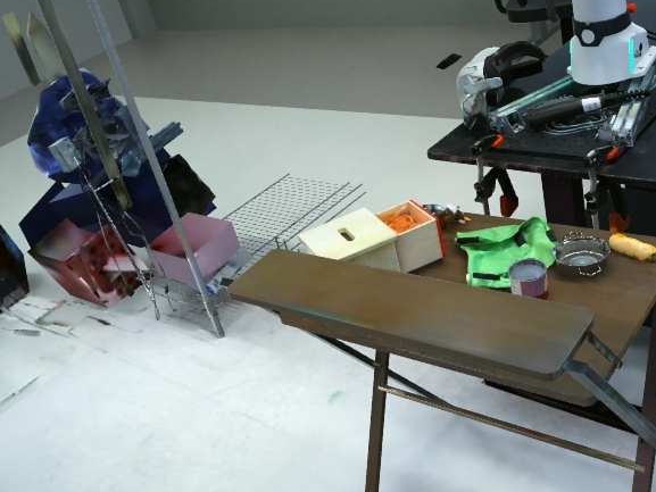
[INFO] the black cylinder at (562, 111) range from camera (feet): 5.8
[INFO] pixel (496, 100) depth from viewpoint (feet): 6.0
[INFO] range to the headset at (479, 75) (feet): 6.0
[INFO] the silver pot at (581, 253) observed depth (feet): 4.9
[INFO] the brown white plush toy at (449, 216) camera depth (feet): 5.5
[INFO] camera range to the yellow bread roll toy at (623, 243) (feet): 4.7
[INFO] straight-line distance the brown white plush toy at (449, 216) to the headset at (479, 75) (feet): 1.2
